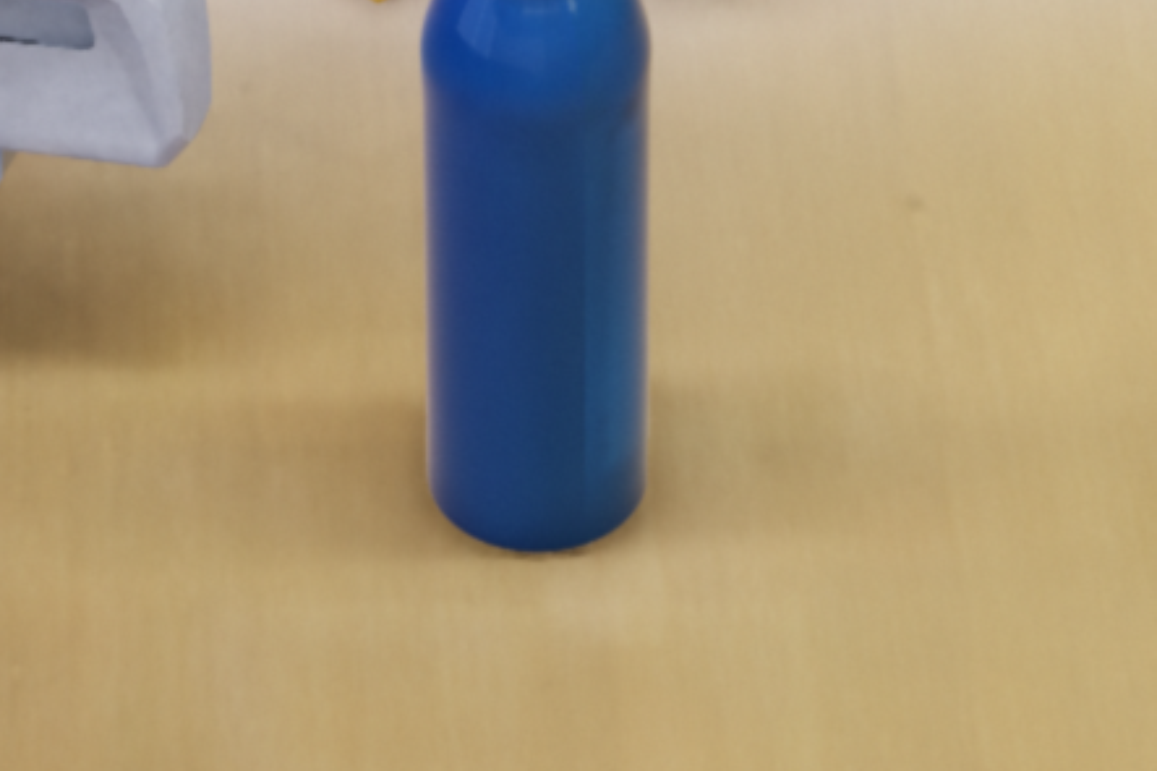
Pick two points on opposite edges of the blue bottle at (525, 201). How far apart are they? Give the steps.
Actual size ~ 6.7 cm
Edges: (423, 201), (649, 201)
Size in the image = 649 - 423 = 226 px
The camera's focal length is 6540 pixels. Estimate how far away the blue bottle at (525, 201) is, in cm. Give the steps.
Depth = focal length * actual size / size in the image = 6540 * 6.7 / 226 = 193.9 cm
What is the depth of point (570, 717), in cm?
194.8
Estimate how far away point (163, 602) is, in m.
1.99
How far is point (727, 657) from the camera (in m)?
1.97
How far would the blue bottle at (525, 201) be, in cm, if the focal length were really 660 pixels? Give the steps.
Depth = focal length * actual size / size in the image = 660 * 6.7 / 226 = 19.6 cm
